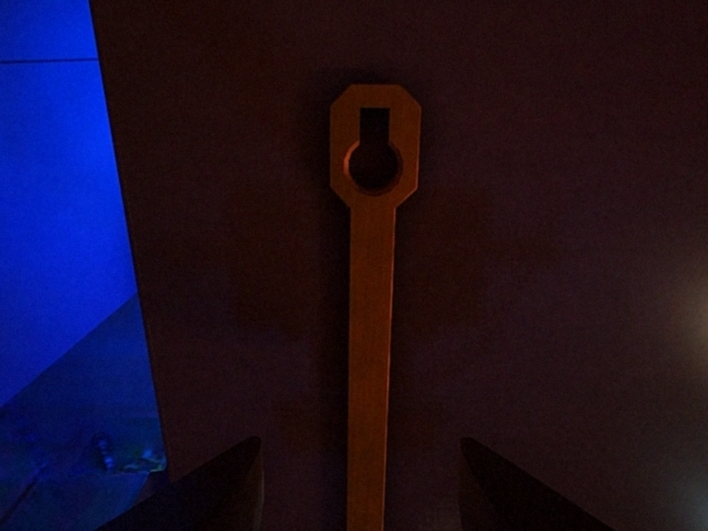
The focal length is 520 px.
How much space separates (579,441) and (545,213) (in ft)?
0.186

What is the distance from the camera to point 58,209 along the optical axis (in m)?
0.883

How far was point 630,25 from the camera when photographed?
0.314 ft

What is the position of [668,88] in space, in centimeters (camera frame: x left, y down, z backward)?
(-6.0, -3.4, -9.9)

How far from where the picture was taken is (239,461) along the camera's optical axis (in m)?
0.078

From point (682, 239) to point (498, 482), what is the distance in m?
0.070

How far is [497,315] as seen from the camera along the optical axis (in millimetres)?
114

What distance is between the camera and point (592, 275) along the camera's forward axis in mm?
111

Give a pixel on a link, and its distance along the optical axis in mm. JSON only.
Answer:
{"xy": [368, 243], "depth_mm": 103}

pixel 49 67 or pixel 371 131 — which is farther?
pixel 49 67

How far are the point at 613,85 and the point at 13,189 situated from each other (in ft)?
3.271

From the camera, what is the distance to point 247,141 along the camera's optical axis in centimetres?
10.3

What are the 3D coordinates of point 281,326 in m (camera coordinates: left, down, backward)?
(0.016, 0.014, -0.115)

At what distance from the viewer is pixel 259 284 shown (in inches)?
4.40

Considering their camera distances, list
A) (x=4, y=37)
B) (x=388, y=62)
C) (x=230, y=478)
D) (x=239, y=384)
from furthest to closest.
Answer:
(x=4, y=37) > (x=239, y=384) > (x=388, y=62) > (x=230, y=478)

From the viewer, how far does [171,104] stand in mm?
101

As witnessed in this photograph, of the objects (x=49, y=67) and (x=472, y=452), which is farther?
(x=49, y=67)

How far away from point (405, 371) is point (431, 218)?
0.036 m
